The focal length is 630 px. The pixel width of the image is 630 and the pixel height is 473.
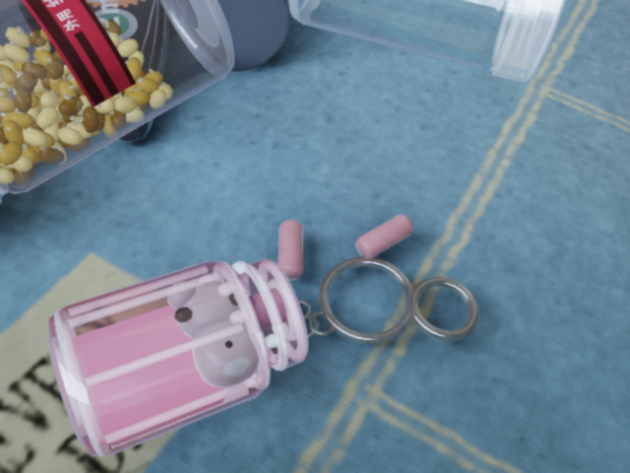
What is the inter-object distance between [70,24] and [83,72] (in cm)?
1.1

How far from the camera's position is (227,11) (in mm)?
203

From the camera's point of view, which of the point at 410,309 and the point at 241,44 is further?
the point at 241,44

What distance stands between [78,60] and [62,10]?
0.012 m

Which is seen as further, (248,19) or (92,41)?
(248,19)

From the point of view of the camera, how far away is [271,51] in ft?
0.720

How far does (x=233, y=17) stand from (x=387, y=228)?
0.090m

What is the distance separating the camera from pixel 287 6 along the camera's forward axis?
20.6 centimetres

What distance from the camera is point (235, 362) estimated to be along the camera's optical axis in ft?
0.423

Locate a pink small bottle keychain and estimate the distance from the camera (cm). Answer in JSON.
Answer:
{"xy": [127, 354], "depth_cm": 12.2}

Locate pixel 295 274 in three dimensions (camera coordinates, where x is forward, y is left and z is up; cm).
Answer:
(16.5, 0.5, -1.0)

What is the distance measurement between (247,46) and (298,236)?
0.269ft

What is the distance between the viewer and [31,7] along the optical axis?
0.149m

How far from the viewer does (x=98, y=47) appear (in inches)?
5.94

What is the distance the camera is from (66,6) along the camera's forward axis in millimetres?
150

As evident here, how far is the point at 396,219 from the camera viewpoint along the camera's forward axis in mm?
173

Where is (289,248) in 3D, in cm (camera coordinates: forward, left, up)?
(16.6, 0.7, -0.3)

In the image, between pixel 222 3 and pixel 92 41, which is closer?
pixel 92 41
